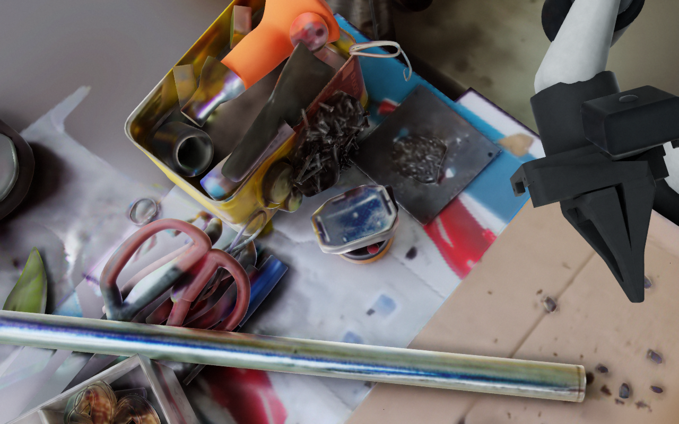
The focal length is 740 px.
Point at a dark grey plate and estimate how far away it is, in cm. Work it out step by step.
Location: (426, 162)
Endpoints: (387, 116), (461, 190)
Span in pixels = √((461 - 387)² + (190 - 116)²) = 105 px
Real span ≈ 10.4 cm
Depth = focal length · real span / span in pixels = 740 · 10.4 / 105 = 73.3 cm
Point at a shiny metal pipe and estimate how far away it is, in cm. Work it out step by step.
Location: (43, 326)
Endpoints: (290, 373), (294, 338)
Span in pixels = √((294 - 290)² + (373 - 338)²) = 35 px
Real span ≈ 2.9 cm
Depth = focal length · real span / span in pixels = 740 · 2.9 / 35 = 61.3 cm
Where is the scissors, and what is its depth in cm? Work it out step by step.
Location: (186, 275)
Endpoints: (105, 265), (249, 279)
Span in pixels = √((249 - 105)² + (279 - 265)²) = 145 px
Real span ≈ 12.8 cm
Depth = focal length · real span / span in pixels = 740 · 12.8 / 145 = 65.3 cm
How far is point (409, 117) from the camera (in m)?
0.717
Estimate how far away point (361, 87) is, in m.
0.699
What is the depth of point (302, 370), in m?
0.618
